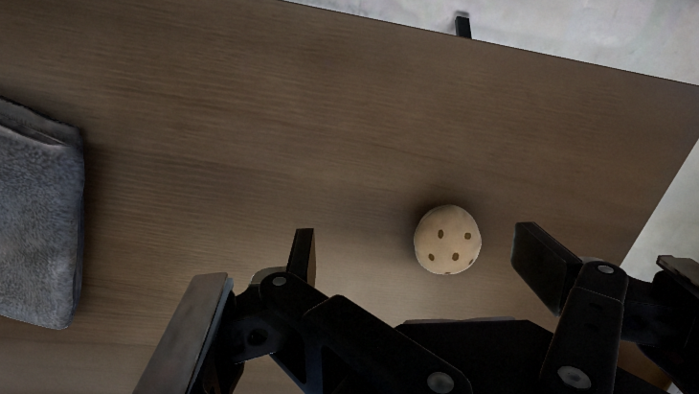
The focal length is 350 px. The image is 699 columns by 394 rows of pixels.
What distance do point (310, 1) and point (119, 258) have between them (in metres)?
0.744

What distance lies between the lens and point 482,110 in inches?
9.20

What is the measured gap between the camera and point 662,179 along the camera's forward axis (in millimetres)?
259

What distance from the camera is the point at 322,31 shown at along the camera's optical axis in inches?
8.30

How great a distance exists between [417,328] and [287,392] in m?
0.321

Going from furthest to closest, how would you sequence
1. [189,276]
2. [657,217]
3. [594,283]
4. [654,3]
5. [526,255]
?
[657,217], [654,3], [189,276], [526,255], [594,283]

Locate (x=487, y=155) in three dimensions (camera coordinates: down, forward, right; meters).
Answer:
(-0.029, 0.248, 0.097)

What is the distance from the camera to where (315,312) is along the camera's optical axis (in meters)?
0.088

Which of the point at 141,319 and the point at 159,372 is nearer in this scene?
the point at 159,372

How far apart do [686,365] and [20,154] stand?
0.317 metres

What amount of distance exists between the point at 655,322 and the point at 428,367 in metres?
0.083

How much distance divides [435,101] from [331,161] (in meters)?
0.080

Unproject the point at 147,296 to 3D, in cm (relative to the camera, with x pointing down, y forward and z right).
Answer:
(8.2, 29.8, -16.7)

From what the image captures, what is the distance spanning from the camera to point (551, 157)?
0.249 meters

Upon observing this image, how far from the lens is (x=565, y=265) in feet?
0.386

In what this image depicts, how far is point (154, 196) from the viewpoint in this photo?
0.257 metres

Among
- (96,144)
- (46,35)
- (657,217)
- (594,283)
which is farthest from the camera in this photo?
(657,217)

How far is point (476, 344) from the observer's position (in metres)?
0.084

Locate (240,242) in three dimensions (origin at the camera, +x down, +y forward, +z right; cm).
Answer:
(3.5, 27.6, -8.4)

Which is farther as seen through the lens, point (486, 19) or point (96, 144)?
point (486, 19)

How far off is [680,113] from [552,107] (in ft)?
0.295

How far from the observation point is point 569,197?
0.264 metres
